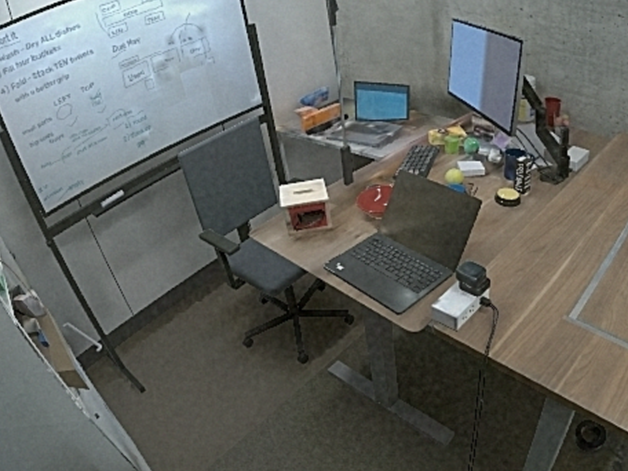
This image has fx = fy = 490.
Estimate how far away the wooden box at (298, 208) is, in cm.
150.1
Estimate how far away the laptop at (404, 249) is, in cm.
137.1
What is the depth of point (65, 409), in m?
1.204
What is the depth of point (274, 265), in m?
2.039
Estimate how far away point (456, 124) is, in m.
2.116
